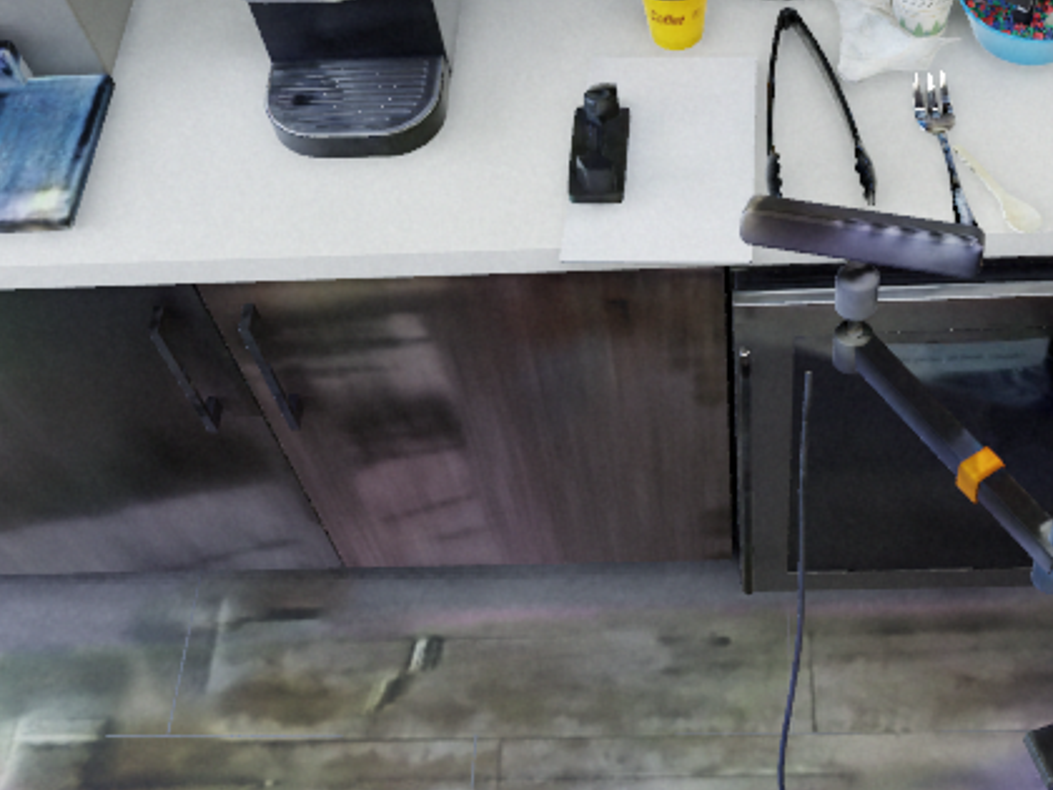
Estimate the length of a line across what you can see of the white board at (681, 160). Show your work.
True size ≈ 20.0 cm
Endpoints: (569, 158), (754, 162)
Size in the image = √((754 - 569)² + (162 - 158)²) = 185 px
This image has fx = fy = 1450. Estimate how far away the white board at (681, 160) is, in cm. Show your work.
Distance from the camera = focal length · true size / size in the image = 1450 · 20.0 / 185 = 156.8 cm
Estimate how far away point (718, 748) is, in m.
2.091
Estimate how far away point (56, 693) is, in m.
2.204
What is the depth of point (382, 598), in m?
2.258
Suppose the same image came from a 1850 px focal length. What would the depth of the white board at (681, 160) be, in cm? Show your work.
Distance from the camera = focal length · true size / size in the image = 1850 · 20.0 / 185 = 200.0 cm
